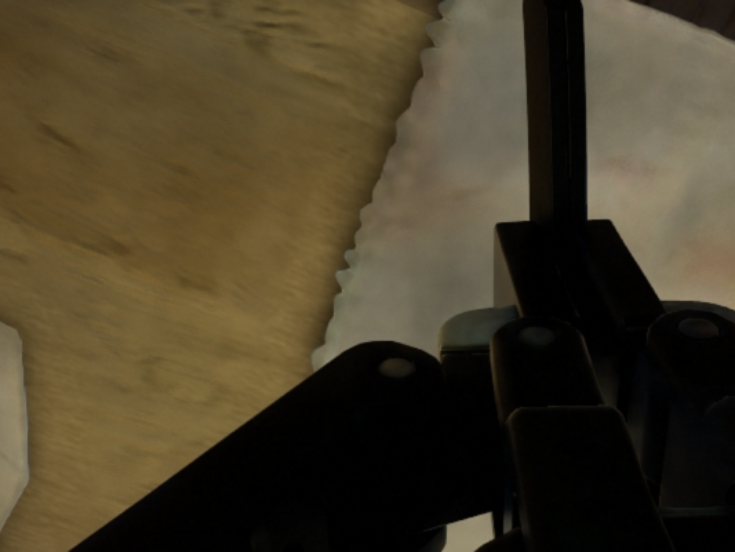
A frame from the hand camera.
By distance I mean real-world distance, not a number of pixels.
I'm wondering how far the spot at pixel (448,64) is from the spot at pixel (732,409). A rough figure will do.
Approx. 0.16 m.
Could you estimate how far the spot at pixel (378,204) is from the camera? A rough figure will do.
Approx. 0.26 m.
What is the depth value of the spot at pixel (614,144)? A rough figure will do.
Approx. 0.26 m.
Using depth, how far is the spot at pixel (390,257) from the spot at pixel (641,333)? A rough figure will do.
Approx. 0.13 m.
